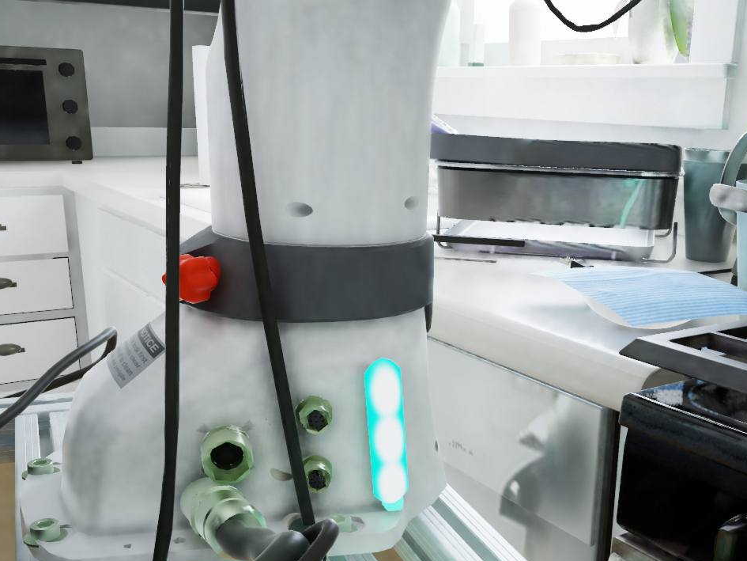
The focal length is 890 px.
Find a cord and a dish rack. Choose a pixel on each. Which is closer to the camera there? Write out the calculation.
Cord: at (66, 361), depth ~ 60.2 cm
Dish rack: at (470, 195), depth ~ 113.3 cm
Compare the depths: 60.2 < 113.3
Closer: cord
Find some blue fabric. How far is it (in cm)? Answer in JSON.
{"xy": [675, 302], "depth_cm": 74.9}
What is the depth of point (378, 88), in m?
0.398
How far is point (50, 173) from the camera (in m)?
2.236
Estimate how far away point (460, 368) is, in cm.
90.2
